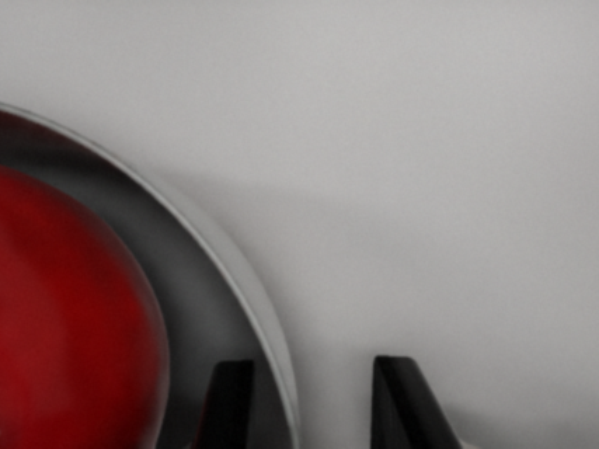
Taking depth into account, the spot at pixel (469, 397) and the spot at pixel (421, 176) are 2 in apart.
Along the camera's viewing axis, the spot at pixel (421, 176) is 5 in out.
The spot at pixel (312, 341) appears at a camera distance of 5 in.
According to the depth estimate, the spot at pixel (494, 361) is 5 in from the camera.
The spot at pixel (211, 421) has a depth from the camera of 3 in.
